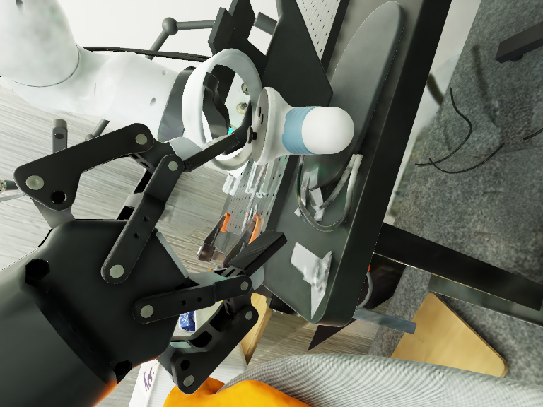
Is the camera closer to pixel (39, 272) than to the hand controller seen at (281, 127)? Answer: Yes.
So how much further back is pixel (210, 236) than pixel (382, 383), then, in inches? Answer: 14.1 in.
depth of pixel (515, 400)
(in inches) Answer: 10.7 in.
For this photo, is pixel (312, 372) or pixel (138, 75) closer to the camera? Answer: Pixel (312, 372).
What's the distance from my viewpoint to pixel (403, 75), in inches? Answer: 9.8 in.
